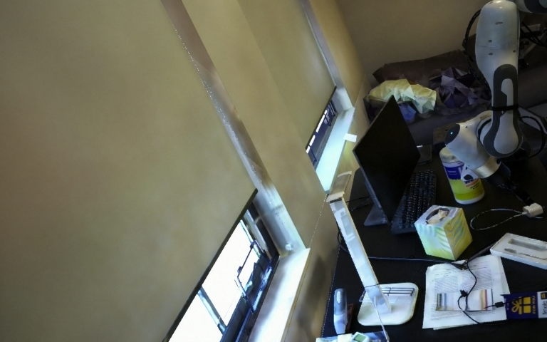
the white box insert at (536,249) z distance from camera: 4.5 feet
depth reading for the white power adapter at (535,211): 4.9 feet
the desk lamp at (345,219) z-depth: 4.4 feet
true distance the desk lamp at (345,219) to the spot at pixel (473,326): 1.4 feet
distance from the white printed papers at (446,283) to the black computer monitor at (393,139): 2.2 feet
